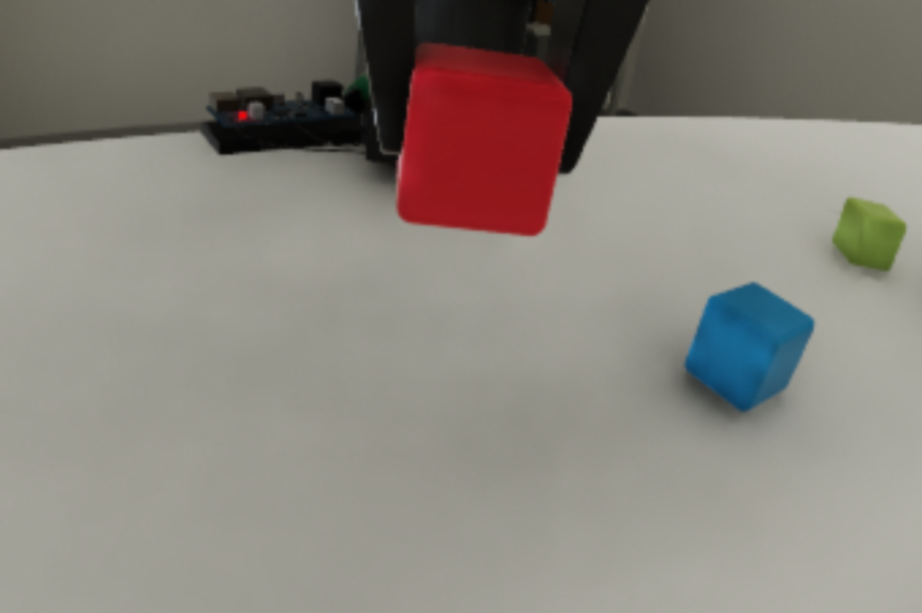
the red toy block seen at x=478, y=131 measured width - 2.5 cm
depth at the green toy block seen at x=869, y=231 - 27.9 cm
